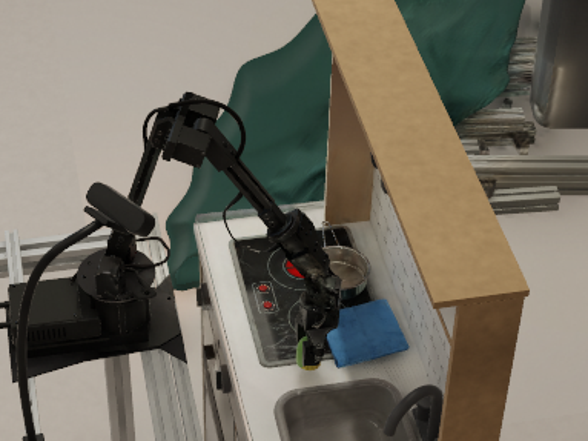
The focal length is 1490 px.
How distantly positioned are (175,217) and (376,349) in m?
1.074

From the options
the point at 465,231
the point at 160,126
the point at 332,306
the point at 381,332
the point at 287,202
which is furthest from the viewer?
the point at 287,202

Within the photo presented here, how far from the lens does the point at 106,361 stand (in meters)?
2.409

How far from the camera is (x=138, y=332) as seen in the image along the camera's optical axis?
204.6 centimetres

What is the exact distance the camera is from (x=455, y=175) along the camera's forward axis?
70.00 inches

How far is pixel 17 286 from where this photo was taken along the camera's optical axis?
6.735 ft

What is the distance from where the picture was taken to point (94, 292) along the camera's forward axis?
199.7 cm

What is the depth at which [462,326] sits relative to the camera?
164.9 centimetres

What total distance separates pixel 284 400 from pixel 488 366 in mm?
431

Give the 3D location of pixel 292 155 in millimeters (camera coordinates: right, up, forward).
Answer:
(-3, 135, 3136)

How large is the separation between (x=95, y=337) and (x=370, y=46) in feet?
1.779

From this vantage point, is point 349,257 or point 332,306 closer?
point 332,306

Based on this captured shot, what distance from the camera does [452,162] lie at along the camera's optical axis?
70.77 inches

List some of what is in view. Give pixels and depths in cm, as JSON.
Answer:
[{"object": "blue cloth", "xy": [370, 320], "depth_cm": 217.1}]

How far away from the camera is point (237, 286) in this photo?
223.3 cm

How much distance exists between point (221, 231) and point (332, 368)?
0.334 m

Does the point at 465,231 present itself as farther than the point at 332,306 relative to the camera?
No

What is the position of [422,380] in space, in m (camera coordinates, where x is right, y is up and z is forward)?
(0.182, -0.225, 2.098)
